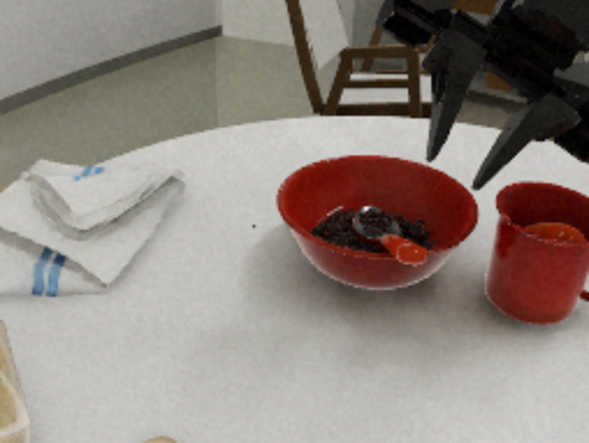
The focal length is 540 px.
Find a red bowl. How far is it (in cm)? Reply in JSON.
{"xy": [441, 207], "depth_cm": 47.9}
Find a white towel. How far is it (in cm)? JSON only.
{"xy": [80, 240], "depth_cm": 42.9}
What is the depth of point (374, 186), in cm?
50.7
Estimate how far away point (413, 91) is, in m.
1.68
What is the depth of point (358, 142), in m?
0.67
